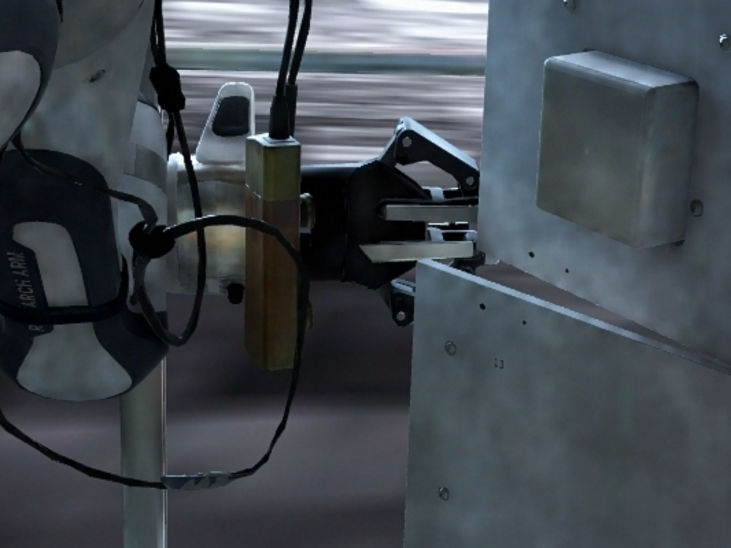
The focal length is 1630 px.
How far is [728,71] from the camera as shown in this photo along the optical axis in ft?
2.589

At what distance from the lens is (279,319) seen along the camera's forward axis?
0.928 metres

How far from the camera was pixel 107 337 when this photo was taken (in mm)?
834

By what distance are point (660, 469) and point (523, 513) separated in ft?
0.359

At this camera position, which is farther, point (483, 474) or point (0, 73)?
point (483, 474)

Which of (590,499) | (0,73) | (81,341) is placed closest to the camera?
(0,73)

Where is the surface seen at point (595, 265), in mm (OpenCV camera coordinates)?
(127, -5, 896)

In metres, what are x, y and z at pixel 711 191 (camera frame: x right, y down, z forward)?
(0.173, -0.042, 0.813)

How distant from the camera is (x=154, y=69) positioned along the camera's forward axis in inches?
36.18

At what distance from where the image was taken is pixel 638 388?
861 mm

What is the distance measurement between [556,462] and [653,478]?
2.63 inches

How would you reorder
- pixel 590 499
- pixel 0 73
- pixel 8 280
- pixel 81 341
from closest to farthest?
pixel 0 73
pixel 8 280
pixel 81 341
pixel 590 499

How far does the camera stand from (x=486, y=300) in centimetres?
92.5

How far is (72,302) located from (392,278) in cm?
27.6

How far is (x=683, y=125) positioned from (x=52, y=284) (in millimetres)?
320

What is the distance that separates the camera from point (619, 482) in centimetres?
88.6

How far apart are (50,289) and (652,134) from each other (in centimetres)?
30.4

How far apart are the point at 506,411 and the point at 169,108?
10.19 inches

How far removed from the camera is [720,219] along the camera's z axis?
812 mm

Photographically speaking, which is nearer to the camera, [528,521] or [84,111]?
[84,111]

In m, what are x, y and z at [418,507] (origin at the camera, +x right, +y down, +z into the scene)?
(0.033, 0.145, 1.007)

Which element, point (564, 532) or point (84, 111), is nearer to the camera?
point (84, 111)

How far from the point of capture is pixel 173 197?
0.968 m
